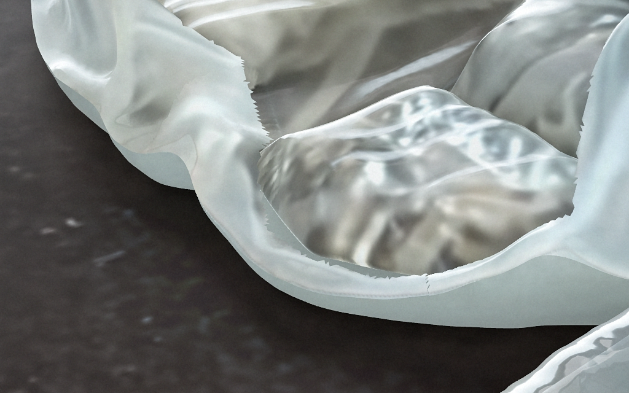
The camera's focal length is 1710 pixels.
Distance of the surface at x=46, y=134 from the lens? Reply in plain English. I'd say 47.8 cm.
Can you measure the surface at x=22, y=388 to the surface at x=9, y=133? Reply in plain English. 11.0 cm or so.
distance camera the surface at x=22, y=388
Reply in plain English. Depth: 39.1 cm.
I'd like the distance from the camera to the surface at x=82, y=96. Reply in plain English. Around 45.3 cm.
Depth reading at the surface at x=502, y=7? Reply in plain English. It's roughly 48.8 cm from the lens.
